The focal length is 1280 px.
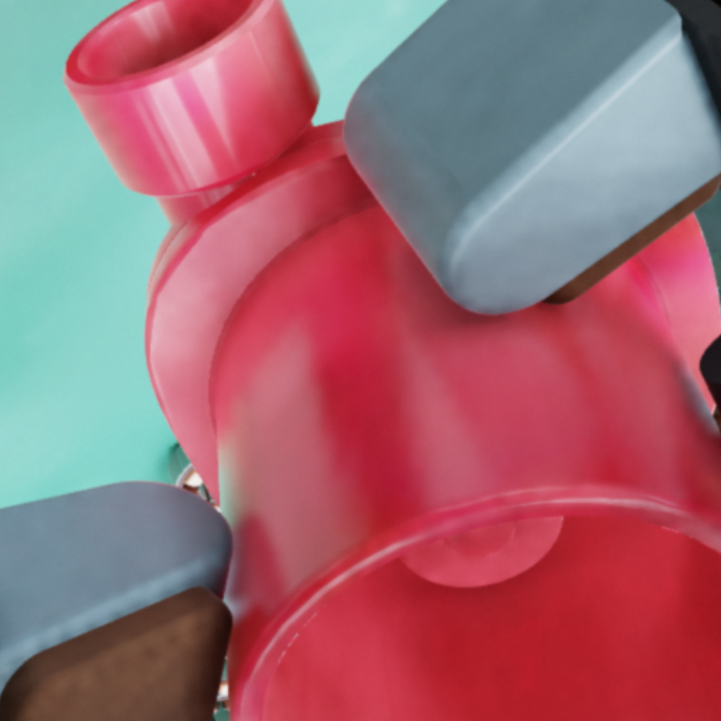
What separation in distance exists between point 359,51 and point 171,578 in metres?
0.348

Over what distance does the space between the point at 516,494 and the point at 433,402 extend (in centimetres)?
1.1

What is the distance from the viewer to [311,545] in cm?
9.0

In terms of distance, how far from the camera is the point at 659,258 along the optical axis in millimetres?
123

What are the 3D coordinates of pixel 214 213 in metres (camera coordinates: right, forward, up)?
(-0.013, 0.115, 0.013)

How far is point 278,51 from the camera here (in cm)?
11.1

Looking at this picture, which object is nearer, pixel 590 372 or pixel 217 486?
pixel 590 372

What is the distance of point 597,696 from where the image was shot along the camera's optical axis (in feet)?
0.392

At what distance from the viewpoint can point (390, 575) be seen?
0.442 ft

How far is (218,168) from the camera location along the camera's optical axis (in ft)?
0.367

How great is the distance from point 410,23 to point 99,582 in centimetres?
35.4

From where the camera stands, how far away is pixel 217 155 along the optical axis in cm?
11.1

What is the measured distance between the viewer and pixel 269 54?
0.110 meters

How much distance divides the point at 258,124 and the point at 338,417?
29 millimetres

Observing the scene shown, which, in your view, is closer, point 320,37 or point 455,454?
point 455,454

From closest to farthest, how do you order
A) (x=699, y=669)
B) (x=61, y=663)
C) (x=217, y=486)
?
1. (x=61, y=663)
2. (x=699, y=669)
3. (x=217, y=486)

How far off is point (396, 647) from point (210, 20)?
0.063 meters

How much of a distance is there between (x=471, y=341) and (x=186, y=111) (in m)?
0.032

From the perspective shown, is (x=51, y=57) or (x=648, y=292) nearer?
(x=648, y=292)

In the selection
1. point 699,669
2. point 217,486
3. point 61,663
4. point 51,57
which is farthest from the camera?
point 51,57

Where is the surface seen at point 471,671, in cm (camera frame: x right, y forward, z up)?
(1.1, 12.6, -3.0)

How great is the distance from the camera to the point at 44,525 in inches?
3.82

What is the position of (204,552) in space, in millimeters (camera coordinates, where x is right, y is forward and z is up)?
(-12, 98, -15)
